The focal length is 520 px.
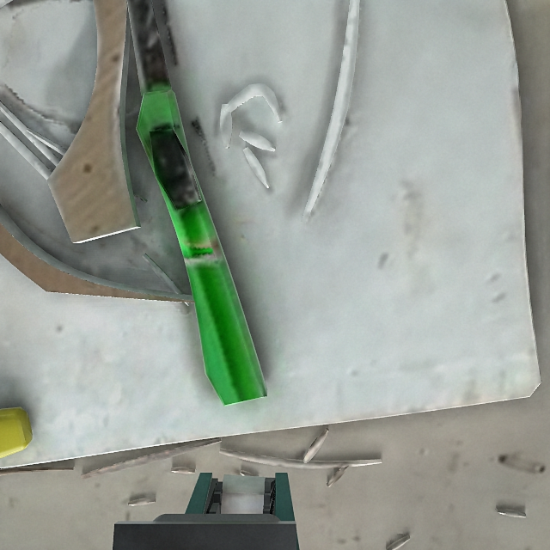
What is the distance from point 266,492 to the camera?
6.43 inches

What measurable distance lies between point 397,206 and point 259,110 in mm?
61

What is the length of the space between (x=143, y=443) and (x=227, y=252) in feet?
0.274

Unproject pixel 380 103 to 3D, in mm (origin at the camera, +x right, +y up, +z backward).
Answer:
(37, 61, -185)

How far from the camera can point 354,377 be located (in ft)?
0.659

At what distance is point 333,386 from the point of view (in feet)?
0.661

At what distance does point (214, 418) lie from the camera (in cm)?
20.4

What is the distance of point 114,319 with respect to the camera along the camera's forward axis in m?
0.198

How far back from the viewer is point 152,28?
6.90 inches

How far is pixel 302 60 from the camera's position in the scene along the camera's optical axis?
183 millimetres

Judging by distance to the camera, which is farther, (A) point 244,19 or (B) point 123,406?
(B) point 123,406

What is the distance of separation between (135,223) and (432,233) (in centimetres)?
10.7

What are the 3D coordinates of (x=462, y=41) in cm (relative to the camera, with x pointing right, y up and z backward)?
(6.6, 8.1, -18.2)

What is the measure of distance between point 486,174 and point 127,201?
0.128m

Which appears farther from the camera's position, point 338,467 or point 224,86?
point 338,467

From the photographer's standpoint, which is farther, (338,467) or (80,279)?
(338,467)

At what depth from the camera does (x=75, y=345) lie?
0.656ft
